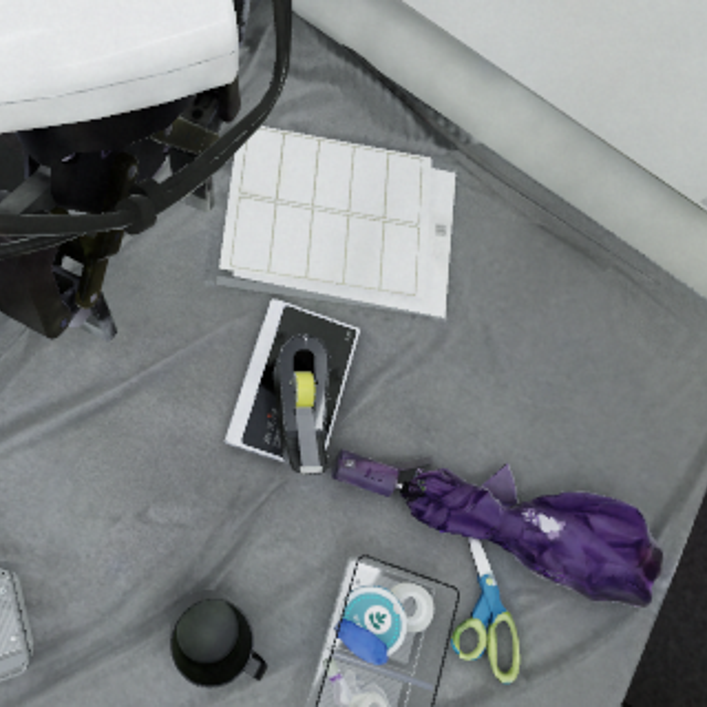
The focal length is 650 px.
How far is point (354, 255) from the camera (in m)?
0.878
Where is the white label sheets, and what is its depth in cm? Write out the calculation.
Position in the image: (370, 233)
Opposite edges: (230, 195), (428, 226)
Size in the image = √((428 − 230)² + (226 − 195)²) = 200 px
Real size ≈ 27.8 cm
Depth = focal length × real size ÷ size in the image = 650 × 27.8 ÷ 200 = 90.3 cm
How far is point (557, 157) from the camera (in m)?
0.905
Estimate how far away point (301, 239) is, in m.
0.870
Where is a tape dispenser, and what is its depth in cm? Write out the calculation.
Position in the image: (299, 454)
Opposite edges: (302, 334), (302, 475)
Size in the image = 475 − 334 = 141 px
Real size ≈ 16.1 cm
Depth = focal length × real size ÷ size in the image = 650 × 16.1 ÷ 141 = 74.2 cm
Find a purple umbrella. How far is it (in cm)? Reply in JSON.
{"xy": [608, 553], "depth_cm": 76.2}
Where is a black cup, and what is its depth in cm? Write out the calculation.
Position in the image: (226, 635)
Opposite edges: (192, 592), (228, 684)
Size in the image = √((228 − 192)² + (684 − 592)²) = 99 px
Real size ≈ 10.4 cm
Depth = focal length × real size ÷ size in the image = 650 × 10.4 ÷ 99 = 68.3 cm
